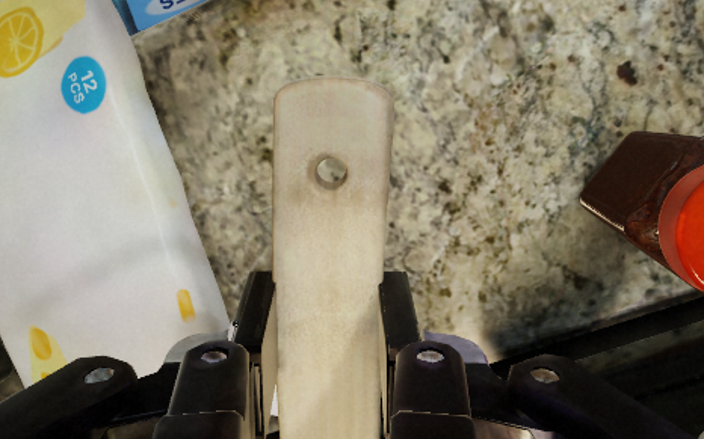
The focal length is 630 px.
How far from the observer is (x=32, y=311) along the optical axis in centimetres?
38.6

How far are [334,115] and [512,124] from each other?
0.272 metres

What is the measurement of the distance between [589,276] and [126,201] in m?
0.286

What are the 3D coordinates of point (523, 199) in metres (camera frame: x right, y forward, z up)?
(0.106, 0.393, 0.013)

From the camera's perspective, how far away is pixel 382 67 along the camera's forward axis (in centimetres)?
39.2

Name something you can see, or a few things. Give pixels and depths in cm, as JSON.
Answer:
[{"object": "white package", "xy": [53, 281], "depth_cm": 38.4}]

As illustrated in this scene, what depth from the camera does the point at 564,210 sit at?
0.390m

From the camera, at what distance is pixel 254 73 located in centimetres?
40.6

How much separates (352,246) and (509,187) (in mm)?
267

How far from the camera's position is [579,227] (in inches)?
15.37

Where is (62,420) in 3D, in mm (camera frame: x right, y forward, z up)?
(-44, 98, -30)

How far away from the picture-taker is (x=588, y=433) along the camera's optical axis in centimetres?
9.6

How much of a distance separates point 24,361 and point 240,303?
1.066 ft

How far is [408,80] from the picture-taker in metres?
0.391

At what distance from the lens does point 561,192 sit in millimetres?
389
